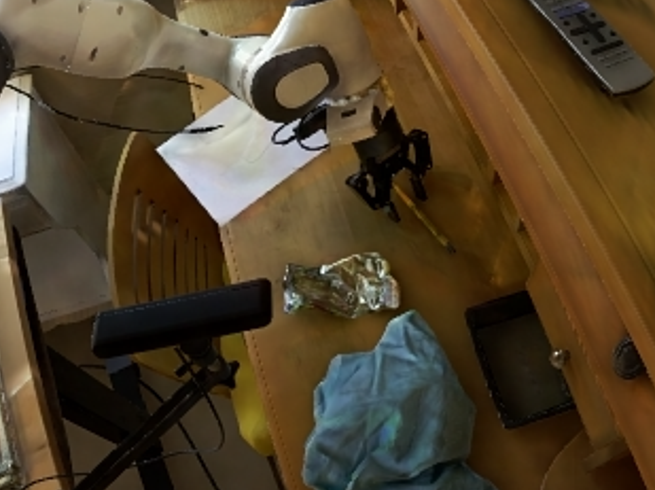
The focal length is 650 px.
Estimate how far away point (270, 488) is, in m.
1.50
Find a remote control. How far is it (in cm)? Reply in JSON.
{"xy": [607, 62], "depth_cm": 51.8}
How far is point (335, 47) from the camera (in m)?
0.77
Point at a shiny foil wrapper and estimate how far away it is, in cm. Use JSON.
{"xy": [363, 276], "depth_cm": 90.9}
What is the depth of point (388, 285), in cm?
89.4
